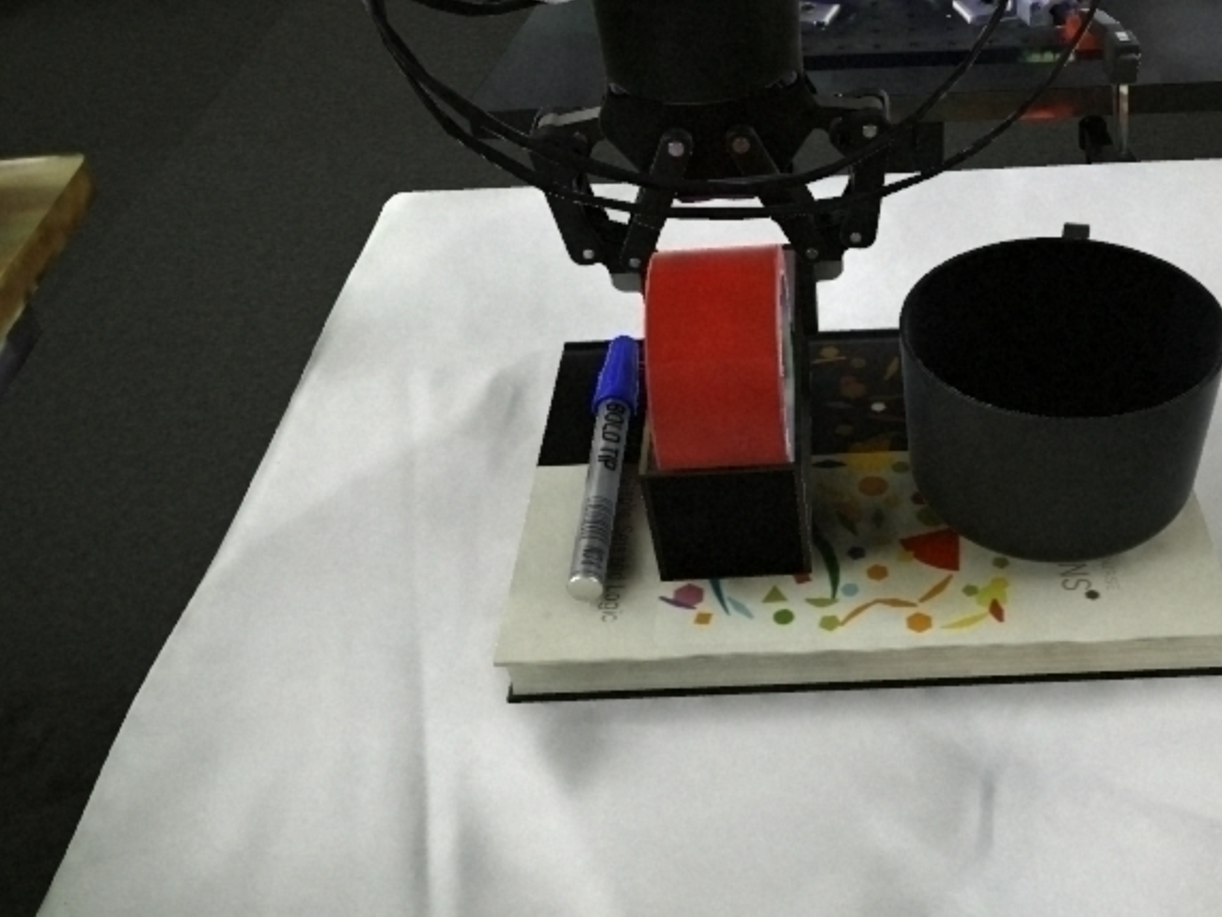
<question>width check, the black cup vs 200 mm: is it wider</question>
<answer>No</answer>
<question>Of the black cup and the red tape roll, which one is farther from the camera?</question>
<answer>The black cup</answer>
